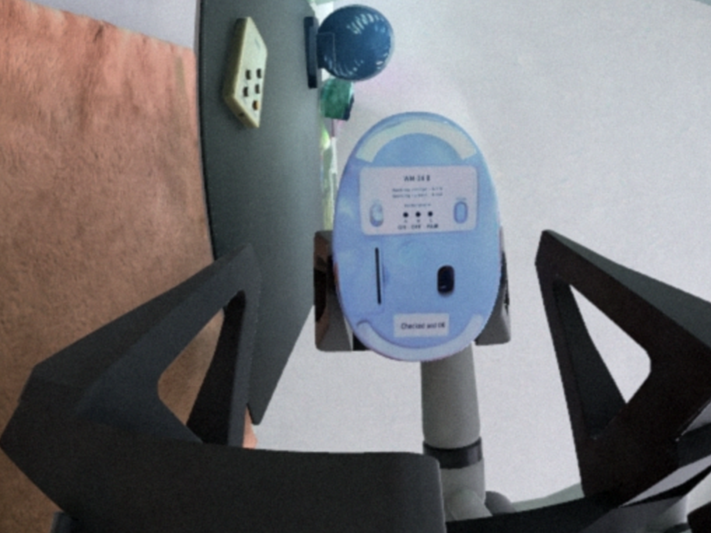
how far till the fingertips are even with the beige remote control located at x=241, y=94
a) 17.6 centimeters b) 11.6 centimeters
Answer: a
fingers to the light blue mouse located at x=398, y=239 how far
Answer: 1.7 centimeters
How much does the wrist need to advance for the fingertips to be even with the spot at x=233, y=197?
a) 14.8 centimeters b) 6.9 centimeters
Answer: a
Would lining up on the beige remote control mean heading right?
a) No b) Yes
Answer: a
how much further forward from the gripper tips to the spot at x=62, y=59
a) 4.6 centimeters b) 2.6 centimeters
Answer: b
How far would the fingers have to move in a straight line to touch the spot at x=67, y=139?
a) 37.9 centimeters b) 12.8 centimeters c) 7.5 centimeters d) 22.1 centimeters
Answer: b
